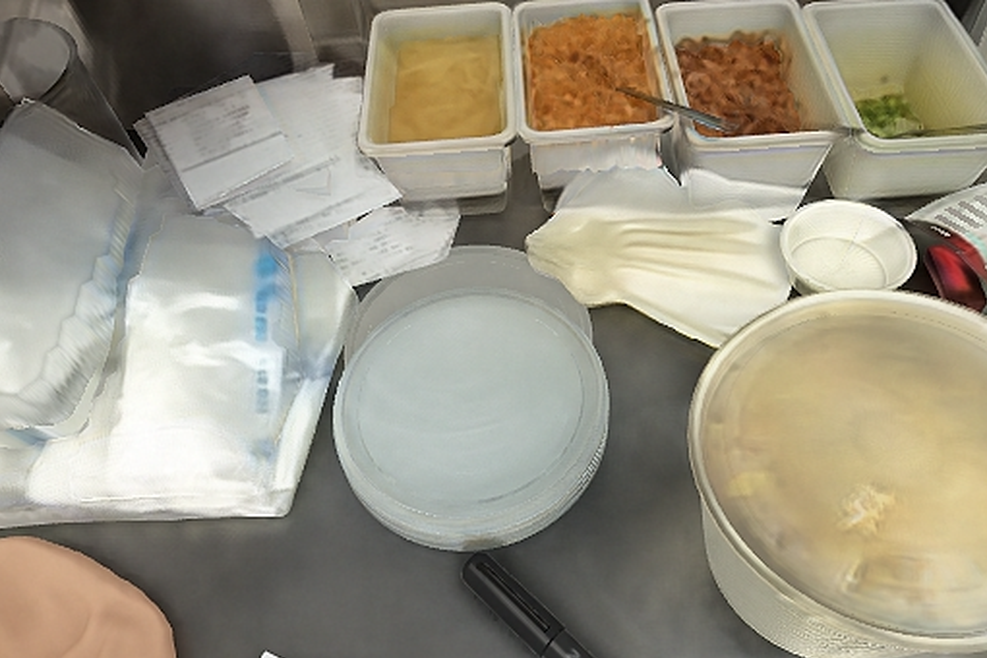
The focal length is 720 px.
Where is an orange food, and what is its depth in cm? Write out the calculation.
Position in the image: (591, 49)
Edges: (530, 77), (646, 69)
Size in pixels = sqrt((646 - 530)^2 + (77 - 69)^2) = 116 px
Physical size ≈ 7.0 cm
Distance = focal length * physical size / size in pixels = 720 * 7.0 / 116 = 43.4 cm
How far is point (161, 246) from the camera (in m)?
0.38
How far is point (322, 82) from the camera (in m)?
0.46
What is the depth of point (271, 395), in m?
0.37
